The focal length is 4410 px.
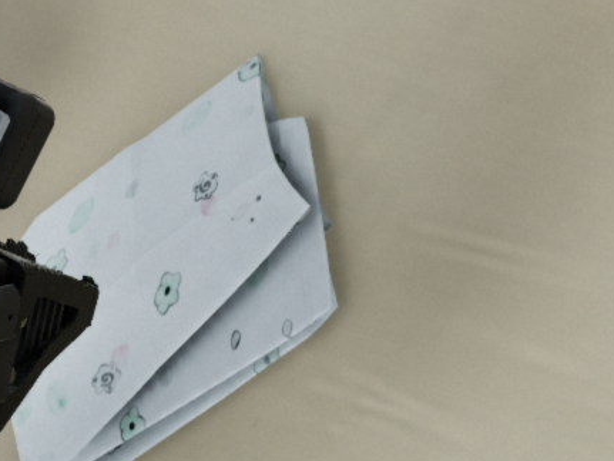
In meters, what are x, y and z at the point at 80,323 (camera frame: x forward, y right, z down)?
(1.631, -0.084, 0.034)

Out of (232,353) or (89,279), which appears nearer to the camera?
(89,279)

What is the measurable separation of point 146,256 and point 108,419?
0.07 m

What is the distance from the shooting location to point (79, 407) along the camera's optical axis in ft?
6.27

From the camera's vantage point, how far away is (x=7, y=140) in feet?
5.05

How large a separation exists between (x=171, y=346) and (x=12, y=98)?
34.9cm

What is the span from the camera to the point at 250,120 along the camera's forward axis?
1.90 metres

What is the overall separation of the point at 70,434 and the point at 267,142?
156 millimetres

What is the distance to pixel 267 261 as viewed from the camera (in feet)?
6.11

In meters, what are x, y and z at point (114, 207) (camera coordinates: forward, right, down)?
(1.941, -0.085, -0.010)

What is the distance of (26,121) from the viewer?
1.54 metres

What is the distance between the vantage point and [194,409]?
6.136 feet

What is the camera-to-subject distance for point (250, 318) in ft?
6.10

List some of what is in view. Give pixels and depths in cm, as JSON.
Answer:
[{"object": "folded white patterned cloth", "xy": [165, 218], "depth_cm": 190.4}]

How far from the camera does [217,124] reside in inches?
75.33

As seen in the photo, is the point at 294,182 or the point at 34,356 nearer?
the point at 34,356

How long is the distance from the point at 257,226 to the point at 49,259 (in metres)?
0.14
